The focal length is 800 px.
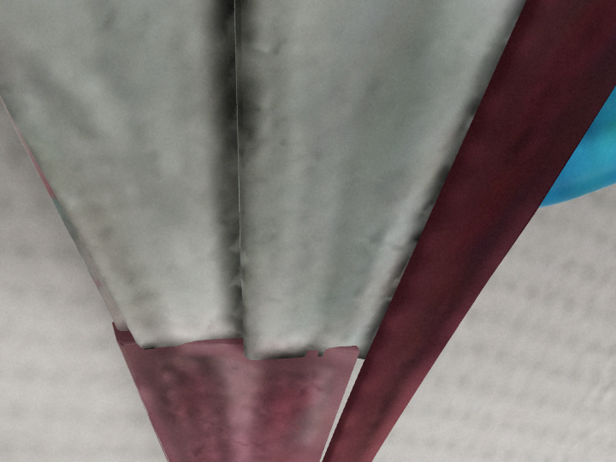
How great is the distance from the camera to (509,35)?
5.42 inches

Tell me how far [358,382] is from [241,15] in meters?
0.09

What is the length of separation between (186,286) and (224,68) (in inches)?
1.96

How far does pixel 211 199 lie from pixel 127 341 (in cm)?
4.2

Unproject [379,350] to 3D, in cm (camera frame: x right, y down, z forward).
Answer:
(1.6, 2.6, 17.6)

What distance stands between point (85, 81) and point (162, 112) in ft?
0.05

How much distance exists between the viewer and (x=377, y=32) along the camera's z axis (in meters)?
0.13

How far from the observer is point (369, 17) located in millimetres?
131

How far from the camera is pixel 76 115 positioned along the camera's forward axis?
137 millimetres

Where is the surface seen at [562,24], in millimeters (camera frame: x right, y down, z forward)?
(42, -34, 134)

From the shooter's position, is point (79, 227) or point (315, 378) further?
point (315, 378)

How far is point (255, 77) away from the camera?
134 millimetres

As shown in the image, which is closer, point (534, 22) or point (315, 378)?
point (534, 22)

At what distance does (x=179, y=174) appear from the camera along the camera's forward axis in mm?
149

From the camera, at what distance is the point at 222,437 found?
194 mm

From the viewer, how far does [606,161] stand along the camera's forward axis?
17.4 cm

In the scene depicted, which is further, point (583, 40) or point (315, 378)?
point (315, 378)

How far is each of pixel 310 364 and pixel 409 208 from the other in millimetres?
46

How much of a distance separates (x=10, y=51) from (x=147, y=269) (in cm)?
5.1

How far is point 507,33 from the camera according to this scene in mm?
137

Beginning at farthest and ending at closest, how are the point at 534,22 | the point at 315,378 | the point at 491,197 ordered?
the point at 315,378, the point at 491,197, the point at 534,22

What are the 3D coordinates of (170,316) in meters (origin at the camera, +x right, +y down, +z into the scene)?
(-0.029, 0.018, 0.170)

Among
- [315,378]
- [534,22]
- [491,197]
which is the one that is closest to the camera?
[534,22]
